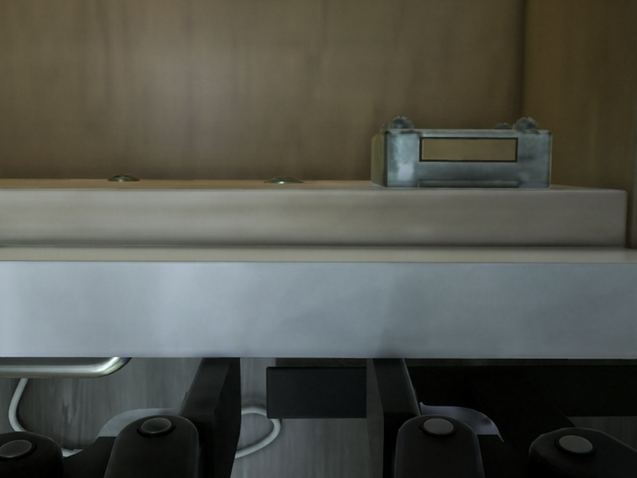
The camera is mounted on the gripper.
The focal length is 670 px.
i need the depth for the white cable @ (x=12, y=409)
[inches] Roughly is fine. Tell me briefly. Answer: About 38 in.
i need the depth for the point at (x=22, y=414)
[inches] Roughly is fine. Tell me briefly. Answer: About 38 in.
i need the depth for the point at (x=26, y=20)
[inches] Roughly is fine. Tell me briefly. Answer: About 9 in.
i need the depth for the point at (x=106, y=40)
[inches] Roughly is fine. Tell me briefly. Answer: About 9 in.
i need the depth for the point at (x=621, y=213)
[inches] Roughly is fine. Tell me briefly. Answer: About 6 in.
